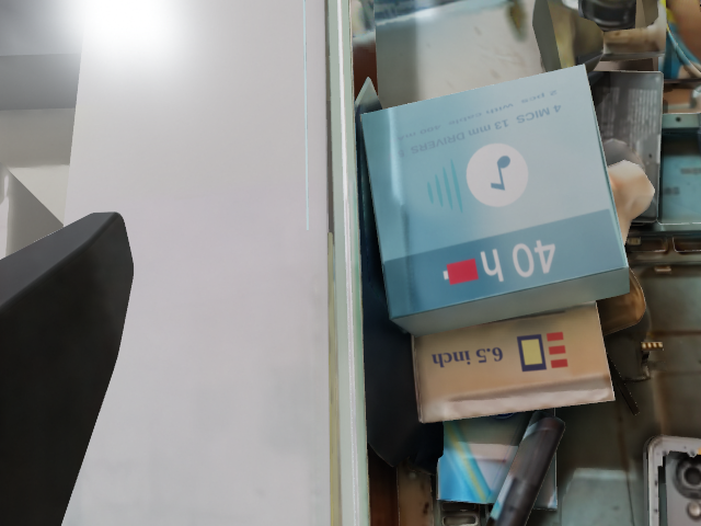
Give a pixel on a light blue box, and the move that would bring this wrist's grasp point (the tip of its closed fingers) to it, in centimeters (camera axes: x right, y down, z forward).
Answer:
(538, 190), offset (6.6, -2.5, 19.9)

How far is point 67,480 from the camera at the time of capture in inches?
3.59

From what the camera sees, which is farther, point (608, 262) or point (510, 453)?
point (510, 453)

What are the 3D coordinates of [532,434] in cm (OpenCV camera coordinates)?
(8.1, 7.6, 33.7)

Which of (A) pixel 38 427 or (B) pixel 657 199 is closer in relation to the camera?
(A) pixel 38 427

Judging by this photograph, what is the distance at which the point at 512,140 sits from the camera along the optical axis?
0.321 metres

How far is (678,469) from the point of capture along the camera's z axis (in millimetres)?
350

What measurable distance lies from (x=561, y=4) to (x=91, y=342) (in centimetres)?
34.5

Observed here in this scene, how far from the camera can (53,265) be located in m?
0.088

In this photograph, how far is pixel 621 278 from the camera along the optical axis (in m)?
0.307

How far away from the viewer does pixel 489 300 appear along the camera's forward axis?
0.312 meters

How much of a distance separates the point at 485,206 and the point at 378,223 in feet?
0.154

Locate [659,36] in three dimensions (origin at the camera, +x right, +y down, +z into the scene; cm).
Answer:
(16.3, -11.9, 40.2)

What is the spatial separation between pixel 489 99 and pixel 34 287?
0.275 metres

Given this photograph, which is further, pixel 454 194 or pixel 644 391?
pixel 644 391

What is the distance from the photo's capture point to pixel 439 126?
0.334 meters

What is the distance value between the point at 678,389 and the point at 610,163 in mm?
116

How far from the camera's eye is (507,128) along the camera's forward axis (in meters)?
0.323
